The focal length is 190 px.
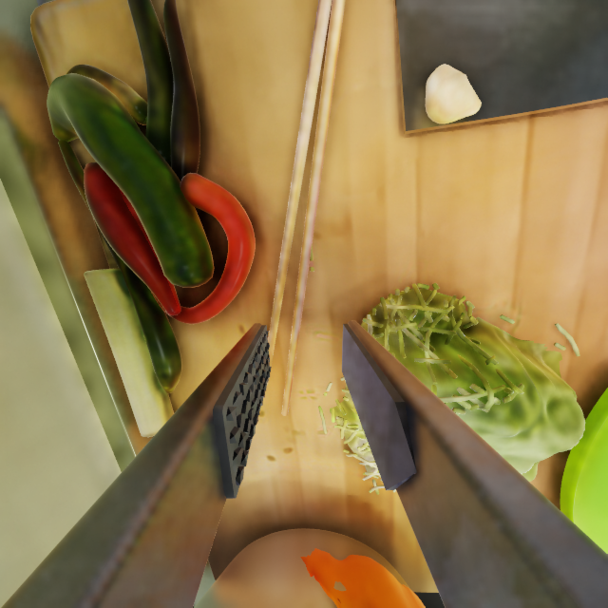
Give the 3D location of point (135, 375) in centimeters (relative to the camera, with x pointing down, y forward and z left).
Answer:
(4.7, 12.3, 11.1)

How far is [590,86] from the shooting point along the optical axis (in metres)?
0.087

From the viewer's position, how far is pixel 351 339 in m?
0.070

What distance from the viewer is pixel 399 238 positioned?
113 mm

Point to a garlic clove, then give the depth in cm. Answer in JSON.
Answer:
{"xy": [453, 104], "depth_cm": 8.5}

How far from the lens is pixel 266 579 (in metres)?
0.124

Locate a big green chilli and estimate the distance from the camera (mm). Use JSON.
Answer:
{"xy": [176, 248], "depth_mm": 97}

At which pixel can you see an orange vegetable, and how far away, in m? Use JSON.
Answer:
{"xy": [378, 591], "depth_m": 0.119}

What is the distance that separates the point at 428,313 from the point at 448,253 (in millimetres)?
39

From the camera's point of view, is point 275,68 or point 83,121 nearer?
point 83,121

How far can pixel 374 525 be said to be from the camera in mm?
163

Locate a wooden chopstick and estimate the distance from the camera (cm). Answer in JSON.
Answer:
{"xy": [326, 89], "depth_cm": 9.6}

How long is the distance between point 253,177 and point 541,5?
15.2 cm

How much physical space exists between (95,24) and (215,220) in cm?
11.4

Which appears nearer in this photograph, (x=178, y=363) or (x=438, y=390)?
(x=438, y=390)

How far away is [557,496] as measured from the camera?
14.4cm

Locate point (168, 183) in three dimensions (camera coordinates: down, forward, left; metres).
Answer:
(-0.059, 0.092, 0.066)

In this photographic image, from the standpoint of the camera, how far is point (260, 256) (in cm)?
12.1

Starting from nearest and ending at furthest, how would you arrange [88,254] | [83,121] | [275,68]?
1. [83,121]
2. [275,68]
3. [88,254]

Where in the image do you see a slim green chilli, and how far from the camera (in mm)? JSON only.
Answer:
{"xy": [157, 53], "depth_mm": 92}

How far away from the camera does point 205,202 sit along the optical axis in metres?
0.099

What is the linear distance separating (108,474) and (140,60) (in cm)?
26.5
